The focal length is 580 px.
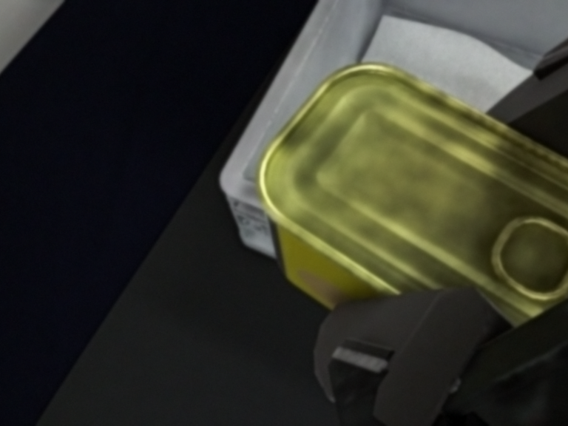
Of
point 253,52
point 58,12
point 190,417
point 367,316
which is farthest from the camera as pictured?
point 58,12

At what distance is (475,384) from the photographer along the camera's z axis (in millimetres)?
79

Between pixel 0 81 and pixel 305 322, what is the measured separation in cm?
39.2

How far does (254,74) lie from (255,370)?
284 mm

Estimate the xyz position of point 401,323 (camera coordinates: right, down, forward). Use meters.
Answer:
(0.023, 0.021, 0.111)

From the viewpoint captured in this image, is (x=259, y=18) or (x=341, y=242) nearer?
(x=341, y=242)

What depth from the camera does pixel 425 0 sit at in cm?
55.2

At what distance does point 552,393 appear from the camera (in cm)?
7.6

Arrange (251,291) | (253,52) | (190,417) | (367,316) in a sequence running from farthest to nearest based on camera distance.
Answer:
(253,52), (251,291), (190,417), (367,316)

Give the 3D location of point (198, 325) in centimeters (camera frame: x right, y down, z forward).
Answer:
(-6.9, 9.1, 47.7)

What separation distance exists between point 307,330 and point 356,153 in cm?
33.5

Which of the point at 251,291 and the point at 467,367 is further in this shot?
the point at 251,291

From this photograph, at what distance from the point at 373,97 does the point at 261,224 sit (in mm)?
279

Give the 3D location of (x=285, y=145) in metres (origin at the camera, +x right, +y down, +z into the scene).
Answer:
(0.001, -0.018, 0.152)

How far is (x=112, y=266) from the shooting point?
507mm

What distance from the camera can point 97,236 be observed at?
1.705 ft

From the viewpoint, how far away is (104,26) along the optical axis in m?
0.615

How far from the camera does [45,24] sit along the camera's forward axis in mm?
624

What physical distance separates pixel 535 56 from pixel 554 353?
543mm

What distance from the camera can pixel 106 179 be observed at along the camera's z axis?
542mm

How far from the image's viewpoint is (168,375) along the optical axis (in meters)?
0.464

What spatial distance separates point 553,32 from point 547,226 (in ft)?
1.471

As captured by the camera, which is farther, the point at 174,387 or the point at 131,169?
the point at 131,169
